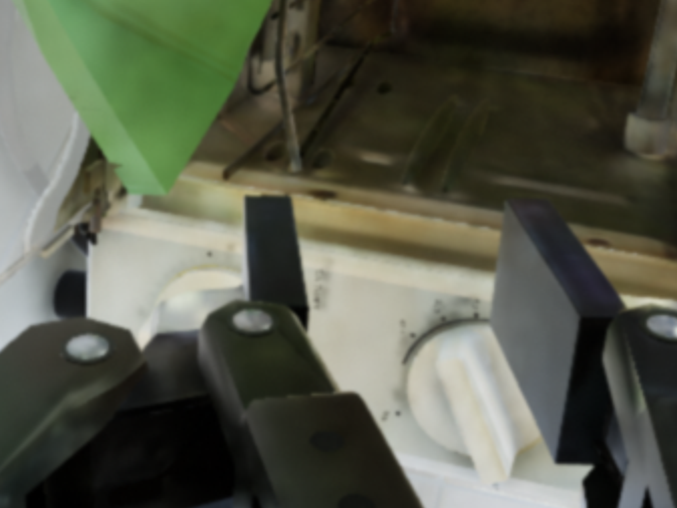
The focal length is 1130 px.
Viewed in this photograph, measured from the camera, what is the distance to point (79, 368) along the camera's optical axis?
11.5 centimetres

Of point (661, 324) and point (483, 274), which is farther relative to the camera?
point (483, 274)

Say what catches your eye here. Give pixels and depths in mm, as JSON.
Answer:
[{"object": "oven rack", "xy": [290, 133], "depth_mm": 317}]

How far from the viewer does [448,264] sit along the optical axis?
0.310 meters

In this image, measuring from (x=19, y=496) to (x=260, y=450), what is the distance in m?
0.024

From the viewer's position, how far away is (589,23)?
0.489m

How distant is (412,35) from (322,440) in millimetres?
424

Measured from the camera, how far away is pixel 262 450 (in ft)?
0.325

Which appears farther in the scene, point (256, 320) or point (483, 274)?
point (483, 274)

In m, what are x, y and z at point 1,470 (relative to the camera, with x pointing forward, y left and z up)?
(0.099, 0.030, -0.019)

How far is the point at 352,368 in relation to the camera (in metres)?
0.321

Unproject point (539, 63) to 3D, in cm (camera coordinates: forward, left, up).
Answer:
(49.9, -8.6, 8.3)

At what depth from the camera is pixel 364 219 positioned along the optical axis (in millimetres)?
311

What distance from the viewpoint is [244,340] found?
123 millimetres

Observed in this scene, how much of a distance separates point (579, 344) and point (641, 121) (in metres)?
0.265

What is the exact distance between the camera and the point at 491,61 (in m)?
0.503

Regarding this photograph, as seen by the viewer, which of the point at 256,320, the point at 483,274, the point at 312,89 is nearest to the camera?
the point at 256,320
